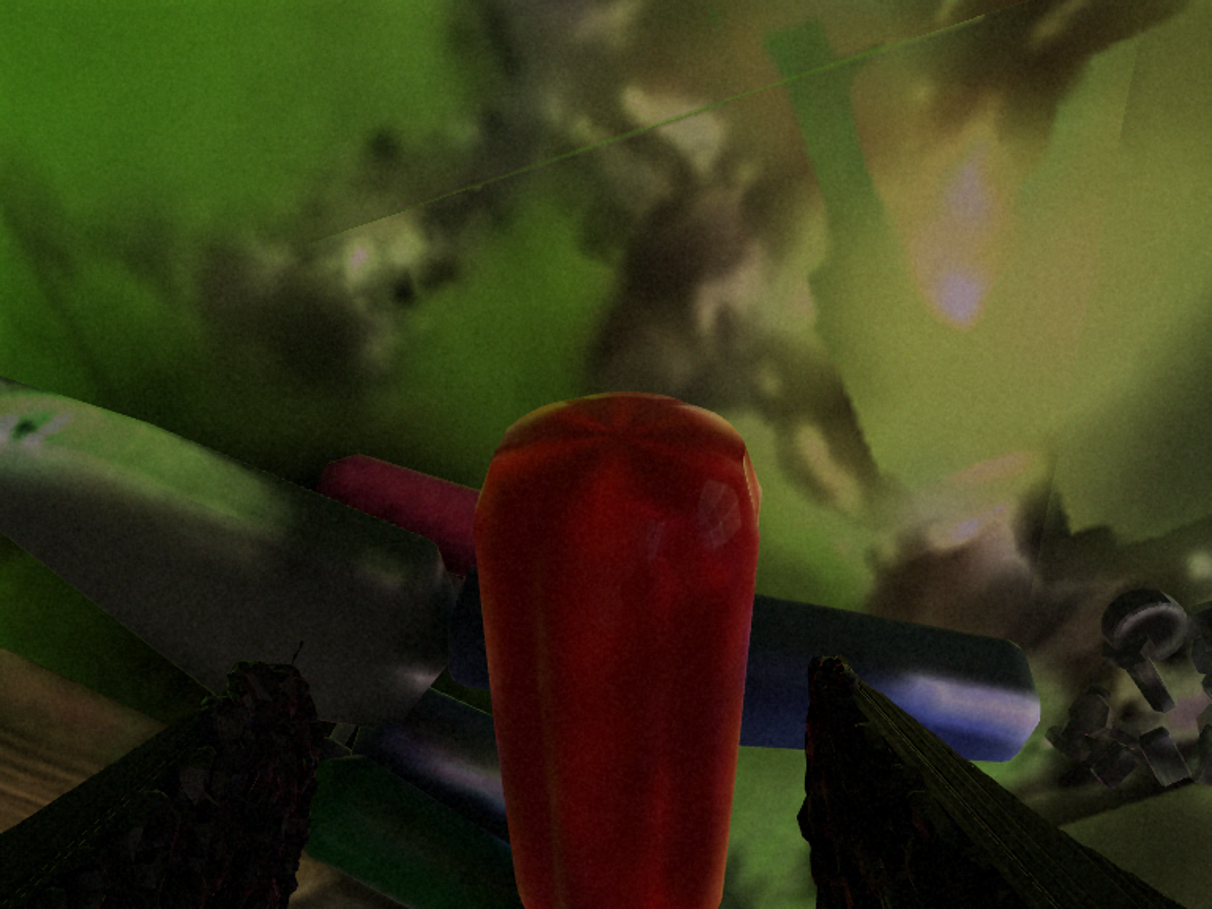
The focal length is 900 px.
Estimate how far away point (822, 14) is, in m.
0.127
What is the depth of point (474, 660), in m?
0.137
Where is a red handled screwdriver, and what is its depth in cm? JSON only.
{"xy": [636, 589], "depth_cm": 8.5}
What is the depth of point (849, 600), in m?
0.167
